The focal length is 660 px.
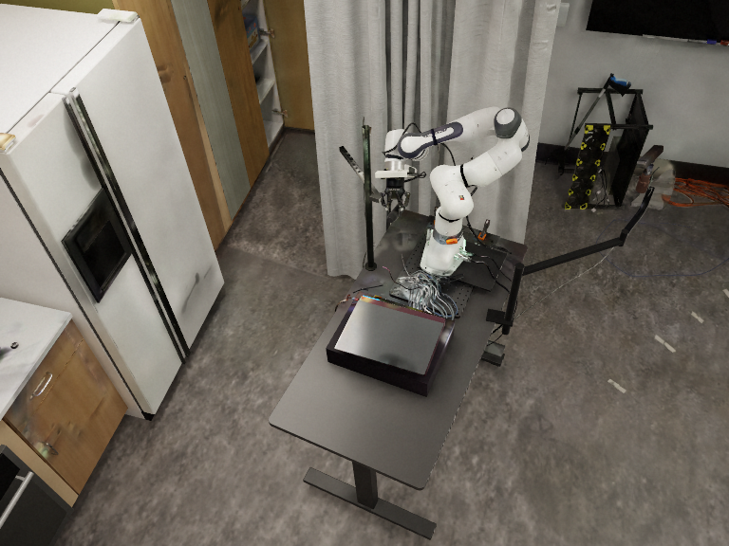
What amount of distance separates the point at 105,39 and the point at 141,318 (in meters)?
1.170

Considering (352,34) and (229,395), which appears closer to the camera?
(352,34)

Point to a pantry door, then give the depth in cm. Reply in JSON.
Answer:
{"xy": [209, 100], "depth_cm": 343.0}

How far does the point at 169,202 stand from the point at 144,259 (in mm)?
299

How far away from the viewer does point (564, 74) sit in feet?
12.650

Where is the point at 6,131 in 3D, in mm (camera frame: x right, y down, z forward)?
(-1126, -446, 2062)

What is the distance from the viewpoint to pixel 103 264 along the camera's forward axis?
2534 mm

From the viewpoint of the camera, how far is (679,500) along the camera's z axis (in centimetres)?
290.7

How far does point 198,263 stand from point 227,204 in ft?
2.094

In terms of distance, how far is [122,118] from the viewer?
2503 millimetres

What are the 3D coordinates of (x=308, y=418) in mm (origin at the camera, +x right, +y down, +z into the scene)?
(-198, 520, 2343)

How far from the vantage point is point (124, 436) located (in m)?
3.221

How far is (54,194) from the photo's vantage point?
7.252 feet

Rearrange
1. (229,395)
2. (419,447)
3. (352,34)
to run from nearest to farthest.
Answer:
(419,447) < (352,34) < (229,395)

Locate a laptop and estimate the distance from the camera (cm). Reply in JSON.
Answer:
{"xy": [409, 346], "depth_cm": 236.0}

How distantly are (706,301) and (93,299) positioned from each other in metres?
3.103

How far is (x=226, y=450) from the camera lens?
3.151 m

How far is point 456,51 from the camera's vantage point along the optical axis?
2.623 metres

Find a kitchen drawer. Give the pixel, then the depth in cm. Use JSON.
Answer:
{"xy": [47, 371], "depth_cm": 256.0}

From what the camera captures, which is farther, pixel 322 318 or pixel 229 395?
pixel 322 318
